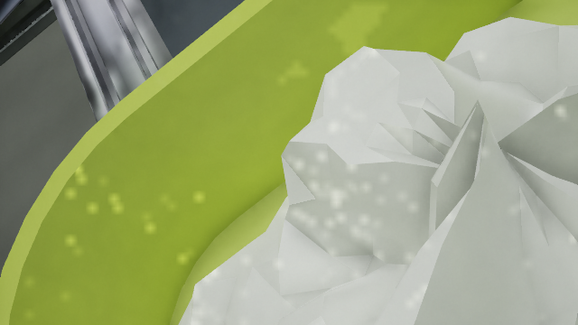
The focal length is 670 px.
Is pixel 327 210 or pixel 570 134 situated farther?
pixel 327 210

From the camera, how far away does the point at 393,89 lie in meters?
0.162

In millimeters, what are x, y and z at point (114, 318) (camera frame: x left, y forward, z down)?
(74, 286, 66)

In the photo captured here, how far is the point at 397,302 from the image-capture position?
0.101m

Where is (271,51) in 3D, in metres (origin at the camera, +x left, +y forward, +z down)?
(0.007, 0.278, -0.046)

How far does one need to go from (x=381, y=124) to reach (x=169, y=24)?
0.284 m

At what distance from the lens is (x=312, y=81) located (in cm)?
29.2

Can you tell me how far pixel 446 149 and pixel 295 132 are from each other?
0.161 meters

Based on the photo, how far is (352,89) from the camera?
0.567ft

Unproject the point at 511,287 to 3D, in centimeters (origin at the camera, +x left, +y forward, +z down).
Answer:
(-3.7, 11.2, 2.1)

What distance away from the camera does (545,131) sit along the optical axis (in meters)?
0.131

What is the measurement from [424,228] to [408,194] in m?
0.013

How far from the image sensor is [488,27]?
20.6cm

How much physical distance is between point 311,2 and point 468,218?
0.590 feet

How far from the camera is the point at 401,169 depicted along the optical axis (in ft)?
0.483

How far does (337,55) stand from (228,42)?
4.9 cm

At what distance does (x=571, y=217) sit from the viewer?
11.9 cm

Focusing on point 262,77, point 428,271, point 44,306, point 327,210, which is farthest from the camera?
point 262,77

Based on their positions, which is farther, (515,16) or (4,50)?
(4,50)

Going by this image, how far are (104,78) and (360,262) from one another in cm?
30.1

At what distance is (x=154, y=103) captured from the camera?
27.4 cm

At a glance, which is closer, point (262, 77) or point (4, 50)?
point (262, 77)

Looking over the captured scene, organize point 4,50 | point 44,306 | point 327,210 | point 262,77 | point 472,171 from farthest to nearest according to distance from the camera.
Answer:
point 4,50 → point 262,77 → point 44,306 → point 327,210 → point 472,171
